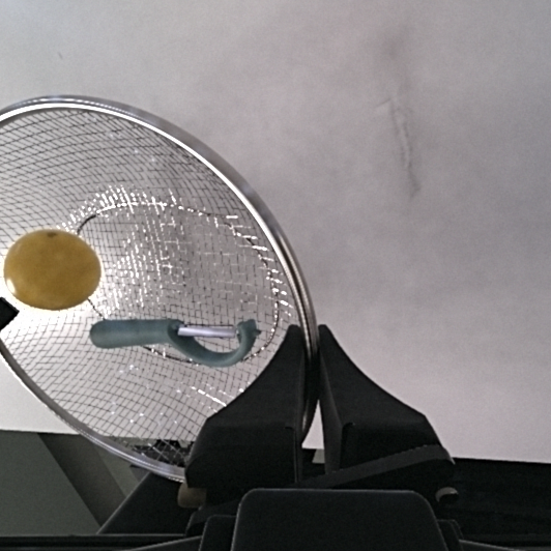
Q: Tell the distance of the fingers tips to the yellow lemon. Measure in centimetres.
A: 18.4
Q: How much lateral travel brings the tool tip in line with the teal peeler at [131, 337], in centimetres? Use signs: + is right.
A: -12.9
Q: Tell me how much farther the gripper must advance to line up with the teal peeler. Measure in centimetres.
A: 6.4
